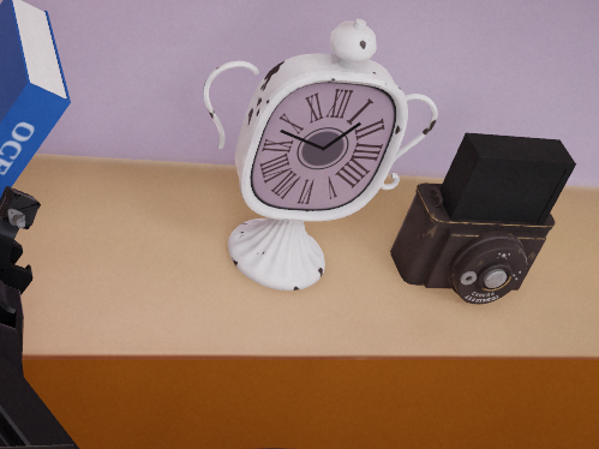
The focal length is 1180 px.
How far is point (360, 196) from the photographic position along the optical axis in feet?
4.061

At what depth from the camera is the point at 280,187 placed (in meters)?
1.202

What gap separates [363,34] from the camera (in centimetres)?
110.7

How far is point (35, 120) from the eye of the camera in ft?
3.276

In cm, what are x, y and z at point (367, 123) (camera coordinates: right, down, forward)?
(6.8, -10.1, 117.3)

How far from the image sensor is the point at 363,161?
3.958 feet

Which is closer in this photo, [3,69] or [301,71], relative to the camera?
[3,69]

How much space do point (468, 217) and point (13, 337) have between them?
542mm

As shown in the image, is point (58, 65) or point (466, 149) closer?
point (58, 65)

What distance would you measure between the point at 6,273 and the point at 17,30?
0.217m

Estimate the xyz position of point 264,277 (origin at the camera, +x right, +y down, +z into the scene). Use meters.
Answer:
(-0.037, 0.056, 1.245)

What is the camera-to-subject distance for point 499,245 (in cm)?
126.7

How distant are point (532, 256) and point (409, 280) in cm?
13.9

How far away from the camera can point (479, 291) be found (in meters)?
1.304

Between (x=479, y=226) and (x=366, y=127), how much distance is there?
0.192 meters

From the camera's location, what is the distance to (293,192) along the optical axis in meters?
1.211

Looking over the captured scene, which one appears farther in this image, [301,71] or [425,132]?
[425,132]

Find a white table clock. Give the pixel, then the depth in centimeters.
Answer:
(304,135), 116.2 centimeters
